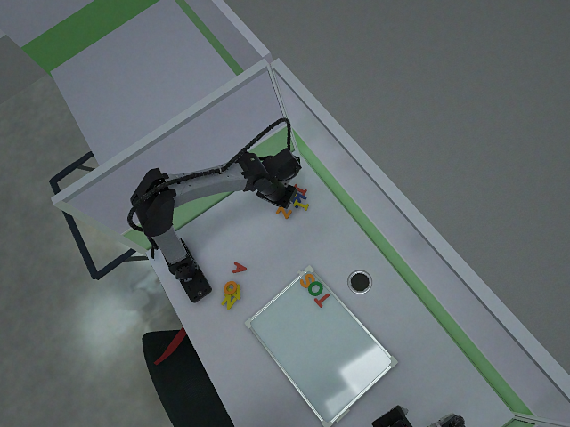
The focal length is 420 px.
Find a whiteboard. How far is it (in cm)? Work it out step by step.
Location: (314, 355)
Endpoints: (273, 298), (362, 395)
Size in pixels = √((362 - 273)² + (395 - 298)²) = 132 px
Real size ≈ 34.4 cm
Distance = focal length × real size / size in pixels = 420 × 34.4 / 132 = 109.5 cm
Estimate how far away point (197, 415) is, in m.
1.141
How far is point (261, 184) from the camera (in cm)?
99.7
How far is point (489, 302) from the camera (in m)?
0.717
